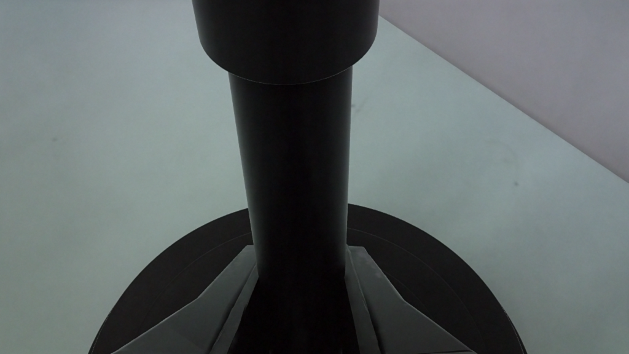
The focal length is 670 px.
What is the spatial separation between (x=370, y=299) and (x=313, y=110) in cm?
3.9

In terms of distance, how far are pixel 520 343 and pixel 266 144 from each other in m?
0.113

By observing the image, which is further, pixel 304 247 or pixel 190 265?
pixel 190 265

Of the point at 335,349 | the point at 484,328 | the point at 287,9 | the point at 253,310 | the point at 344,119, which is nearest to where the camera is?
the point at 287,9

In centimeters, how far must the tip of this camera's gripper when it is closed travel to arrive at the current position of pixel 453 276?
5.1

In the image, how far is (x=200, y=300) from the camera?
0.106 meters

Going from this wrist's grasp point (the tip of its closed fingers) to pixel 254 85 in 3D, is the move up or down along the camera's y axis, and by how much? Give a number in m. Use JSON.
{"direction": "up", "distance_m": 0.025}

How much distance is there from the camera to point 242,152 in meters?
0.093

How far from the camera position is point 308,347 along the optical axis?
0.426ft

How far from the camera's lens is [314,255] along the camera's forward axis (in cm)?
10.6

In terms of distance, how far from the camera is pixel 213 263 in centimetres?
17.6

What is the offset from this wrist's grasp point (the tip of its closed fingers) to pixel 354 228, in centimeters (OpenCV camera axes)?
(1.3, 0.0, 4.1)

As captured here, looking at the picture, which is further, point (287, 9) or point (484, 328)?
point (484, 328)

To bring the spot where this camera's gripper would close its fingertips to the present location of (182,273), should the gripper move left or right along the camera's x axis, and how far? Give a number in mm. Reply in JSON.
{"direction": "left", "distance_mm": 32}

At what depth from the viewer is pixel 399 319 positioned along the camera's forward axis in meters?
0.098

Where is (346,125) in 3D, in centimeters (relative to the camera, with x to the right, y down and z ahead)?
(0.4, -0.7, 9.0)

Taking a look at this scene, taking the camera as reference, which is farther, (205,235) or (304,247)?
(205,235)

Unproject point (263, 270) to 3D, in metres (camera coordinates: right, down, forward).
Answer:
(-0.009, 0.016, 0.114)

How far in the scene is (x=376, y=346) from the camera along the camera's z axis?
90 mm

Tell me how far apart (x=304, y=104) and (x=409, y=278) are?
10.2cm

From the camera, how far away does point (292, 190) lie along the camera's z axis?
9.3 centimetres

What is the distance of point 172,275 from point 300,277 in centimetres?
7.4

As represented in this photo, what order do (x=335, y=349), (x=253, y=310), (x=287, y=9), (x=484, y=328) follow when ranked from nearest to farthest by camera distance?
(x=287, y=9) < (x=253, y=310) < (x=335, y=349) < (x=484, y=328)

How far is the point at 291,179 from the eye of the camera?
0.091 meters

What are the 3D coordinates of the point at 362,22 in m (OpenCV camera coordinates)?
(0.005, -0.017, 0.073)

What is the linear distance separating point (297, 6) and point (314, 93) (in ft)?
0.050

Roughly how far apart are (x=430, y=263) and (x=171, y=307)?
68 mm
